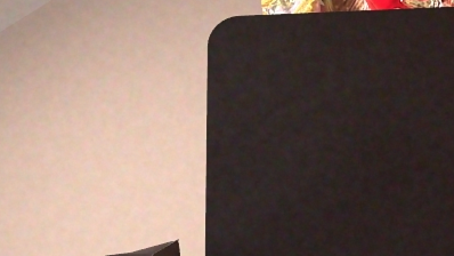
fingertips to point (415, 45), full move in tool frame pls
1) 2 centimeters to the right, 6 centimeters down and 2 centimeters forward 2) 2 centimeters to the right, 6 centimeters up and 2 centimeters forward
2
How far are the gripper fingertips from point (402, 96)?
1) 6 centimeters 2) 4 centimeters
2
